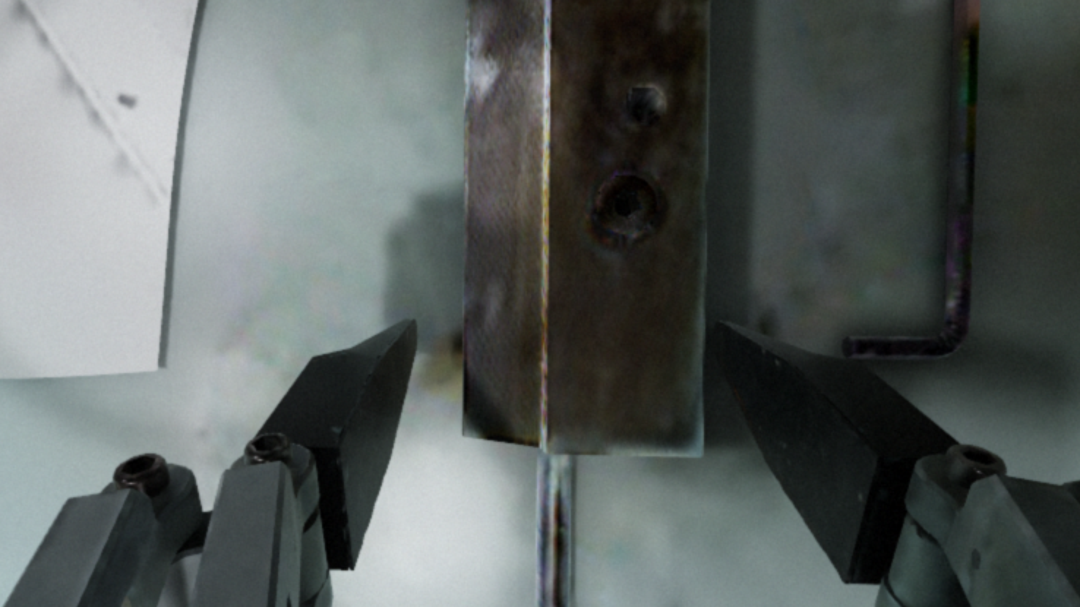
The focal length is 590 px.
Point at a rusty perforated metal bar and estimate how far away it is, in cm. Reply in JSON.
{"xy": [609, 234], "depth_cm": 10.6}
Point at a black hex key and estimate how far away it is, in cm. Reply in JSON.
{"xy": [960, 269], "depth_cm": 13.7}
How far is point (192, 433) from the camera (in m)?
0.151
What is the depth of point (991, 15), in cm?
14.1
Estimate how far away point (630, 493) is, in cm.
14.7
